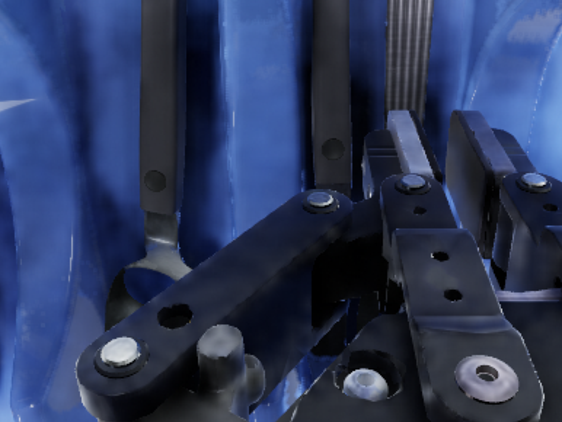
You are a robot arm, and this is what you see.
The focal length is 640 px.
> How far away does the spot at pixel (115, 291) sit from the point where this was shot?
About 0.217 metres from the camera.
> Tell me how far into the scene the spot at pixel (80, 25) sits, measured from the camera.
0.176 metres.
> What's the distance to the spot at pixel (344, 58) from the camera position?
Roughly 0.171 metres.
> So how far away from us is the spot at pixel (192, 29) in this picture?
Somewhere near 0.176 metres.
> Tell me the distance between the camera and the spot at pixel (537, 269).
Maybe 0.107 metres.
